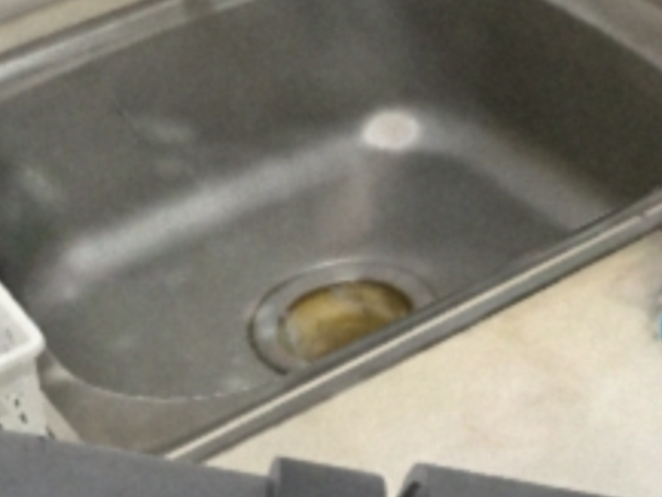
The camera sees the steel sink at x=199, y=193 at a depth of 1134 millimetres.
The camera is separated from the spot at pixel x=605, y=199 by 1047 millimetres.
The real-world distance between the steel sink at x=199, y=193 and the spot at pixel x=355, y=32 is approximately 150 millimetres.
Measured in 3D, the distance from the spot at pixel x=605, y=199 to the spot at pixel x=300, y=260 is 199 millimetres.
